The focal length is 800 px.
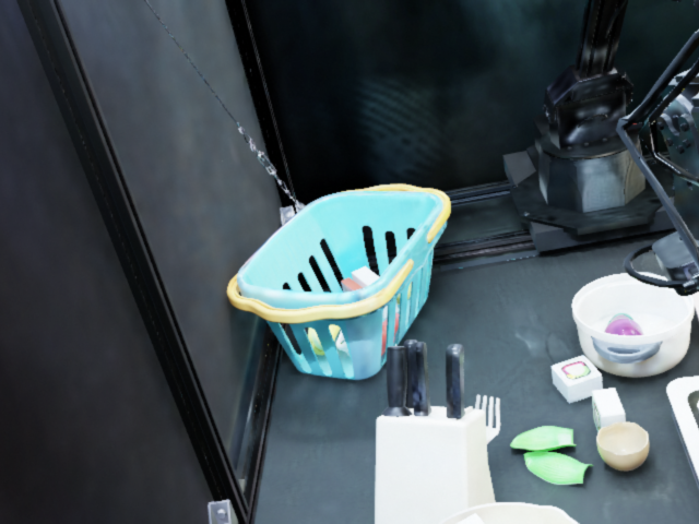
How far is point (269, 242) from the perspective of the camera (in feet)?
3.052

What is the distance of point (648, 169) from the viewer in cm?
36.9

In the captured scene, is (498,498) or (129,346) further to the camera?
(498,498)

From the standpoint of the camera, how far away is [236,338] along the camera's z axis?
870mm

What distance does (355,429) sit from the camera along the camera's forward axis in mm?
814

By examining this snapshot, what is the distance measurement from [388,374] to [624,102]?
567 mm

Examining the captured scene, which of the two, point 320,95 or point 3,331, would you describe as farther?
point 320,95

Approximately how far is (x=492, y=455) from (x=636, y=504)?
135 millimetres

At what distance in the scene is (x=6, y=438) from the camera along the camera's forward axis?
1.367 feet

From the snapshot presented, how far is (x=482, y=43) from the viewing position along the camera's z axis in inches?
45.47

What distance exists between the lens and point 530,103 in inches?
48.27

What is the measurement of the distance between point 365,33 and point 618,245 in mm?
445

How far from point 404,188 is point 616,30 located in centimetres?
30.3

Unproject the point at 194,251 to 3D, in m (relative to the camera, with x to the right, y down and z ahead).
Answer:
(-0.149, -0.010, 0.780)

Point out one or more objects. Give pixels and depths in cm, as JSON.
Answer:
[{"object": "teal basket", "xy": [347, 250], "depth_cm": 103.7}, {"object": "green toy vegetable", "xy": [552, 472], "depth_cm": 69.8}, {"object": "black handled utensil", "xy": [454, 379], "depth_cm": 59.2}, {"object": "husk leaf", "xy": [536, 439], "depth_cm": 74.2}, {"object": "small white block", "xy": [603, 412], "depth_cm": 70.5}]

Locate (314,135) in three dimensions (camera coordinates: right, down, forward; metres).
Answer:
(-0.052, -0.187, 1.192)

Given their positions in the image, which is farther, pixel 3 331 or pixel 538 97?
pixel 538 97

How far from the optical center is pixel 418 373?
60.7cm
